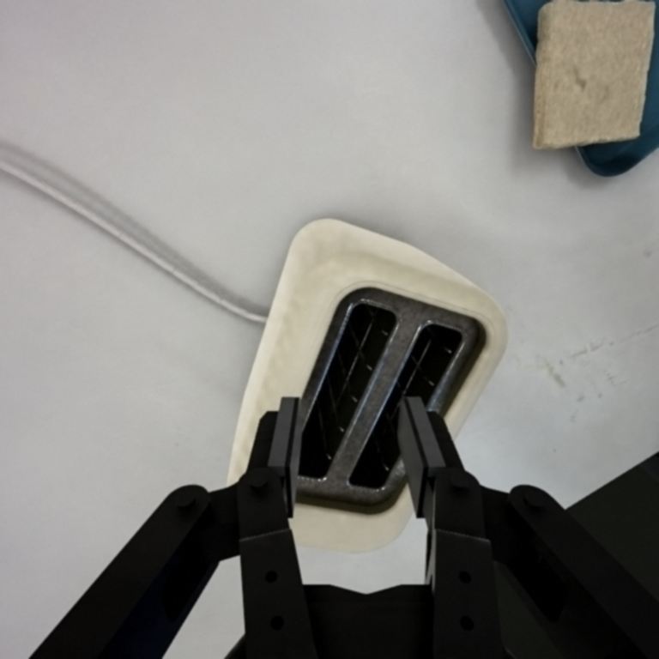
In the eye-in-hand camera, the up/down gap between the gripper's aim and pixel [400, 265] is 3.3 centimeters up.
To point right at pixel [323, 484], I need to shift 1.2 centimeters left and 11.8 centimeters down.
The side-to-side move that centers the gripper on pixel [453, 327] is 6.2 centimeters right.
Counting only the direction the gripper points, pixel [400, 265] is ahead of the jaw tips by 9.0 centimeters.
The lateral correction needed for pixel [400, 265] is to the right.
